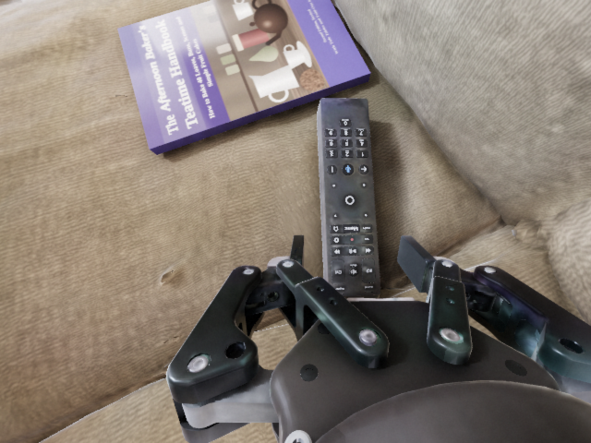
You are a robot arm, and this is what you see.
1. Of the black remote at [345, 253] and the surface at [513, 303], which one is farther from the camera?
the black remote at [345, 253]
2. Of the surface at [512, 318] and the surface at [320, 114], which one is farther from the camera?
the surface at [320, 114]
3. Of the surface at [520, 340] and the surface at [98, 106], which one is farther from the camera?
the surface at [98, 106]
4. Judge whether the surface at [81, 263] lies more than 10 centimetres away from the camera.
yes
